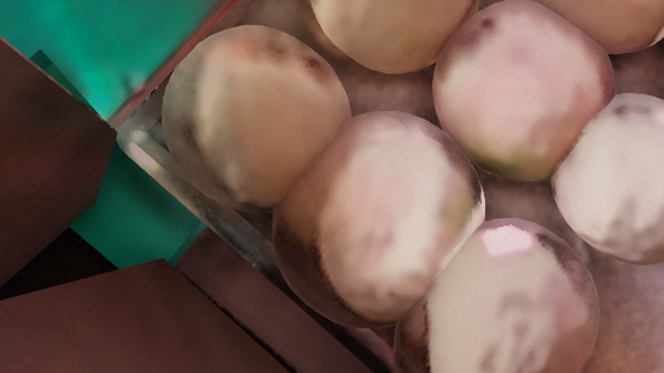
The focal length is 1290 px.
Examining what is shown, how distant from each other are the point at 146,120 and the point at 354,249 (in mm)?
117

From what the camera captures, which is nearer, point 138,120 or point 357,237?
point 357,237

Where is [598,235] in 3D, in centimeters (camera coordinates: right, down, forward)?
(11.0, 2.1, 52.8)

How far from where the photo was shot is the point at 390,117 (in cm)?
54.3

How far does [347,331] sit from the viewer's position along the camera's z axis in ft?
1.790

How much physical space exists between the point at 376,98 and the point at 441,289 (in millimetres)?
95

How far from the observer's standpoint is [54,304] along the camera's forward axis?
474 millimetres

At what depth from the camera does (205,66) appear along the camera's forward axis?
545mm

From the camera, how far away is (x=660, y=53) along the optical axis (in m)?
0.560

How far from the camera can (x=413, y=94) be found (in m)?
0.569

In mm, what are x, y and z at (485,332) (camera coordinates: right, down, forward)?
(62, 58, 517)

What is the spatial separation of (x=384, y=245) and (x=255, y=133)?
0.070 meters

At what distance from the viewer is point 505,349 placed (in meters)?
0.516

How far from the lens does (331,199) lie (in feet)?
1.741

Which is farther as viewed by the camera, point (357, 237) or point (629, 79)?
point (629, 79)

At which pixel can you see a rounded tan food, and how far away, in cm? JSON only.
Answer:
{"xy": [233, 102], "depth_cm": 53.7}

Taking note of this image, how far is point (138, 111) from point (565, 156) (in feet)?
0.612
